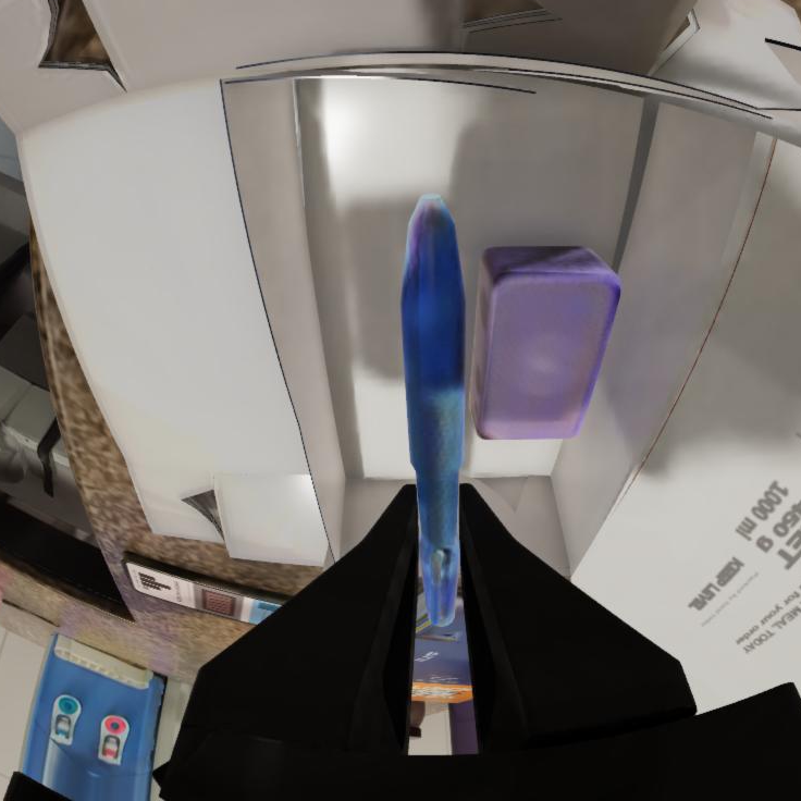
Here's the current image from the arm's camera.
narrower than 80 mm, the purple block? Format: JSON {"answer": true}
How far is the blue pen at pixel column 422, row 279 away from the purple block at pixel column 557, row 316 in mm? Format: JSON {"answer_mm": 77}
How wide does the hand have to open to take the blue pen in mm? Format: JSON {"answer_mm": 11}
i need the depth for the blue pen
I need it in mm. Format: JSON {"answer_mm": 68}
